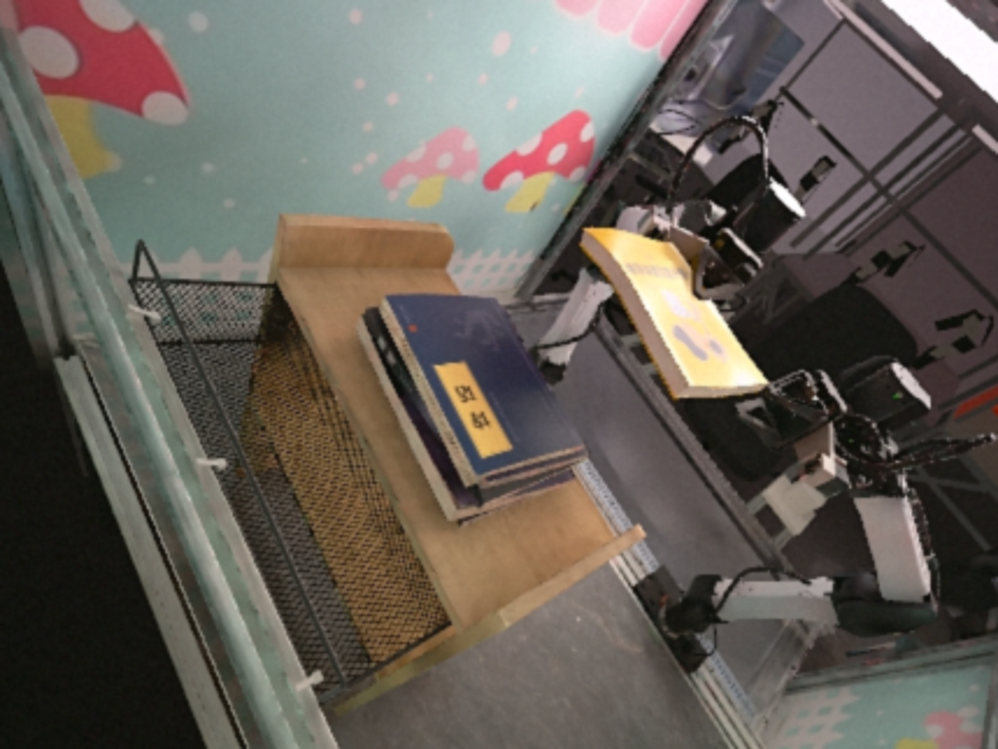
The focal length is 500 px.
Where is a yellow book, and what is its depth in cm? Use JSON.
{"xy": [694, 326], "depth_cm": 51.8}
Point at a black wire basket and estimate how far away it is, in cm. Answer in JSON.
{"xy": [291, 326], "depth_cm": 53.5}
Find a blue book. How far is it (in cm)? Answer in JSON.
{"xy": [459, 371], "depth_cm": 43.2}
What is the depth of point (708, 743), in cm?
95.7
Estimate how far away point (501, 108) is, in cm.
86.0
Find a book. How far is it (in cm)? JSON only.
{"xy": [389, 354], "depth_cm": 44.3}
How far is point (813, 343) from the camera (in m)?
2.163
